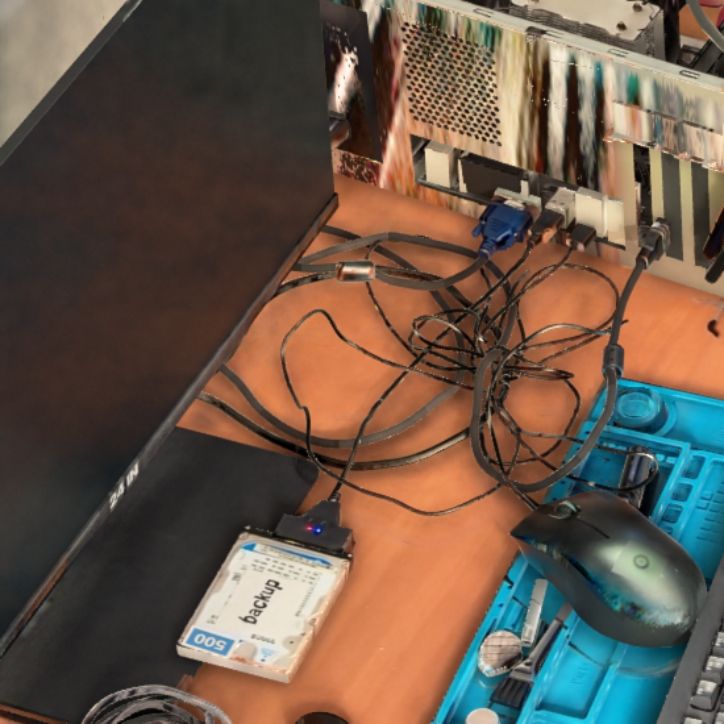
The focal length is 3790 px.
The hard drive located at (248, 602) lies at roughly 2.23 m from the camera.
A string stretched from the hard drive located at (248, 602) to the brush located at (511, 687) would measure 0.17 m.
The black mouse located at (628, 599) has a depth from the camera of 2.18 m.
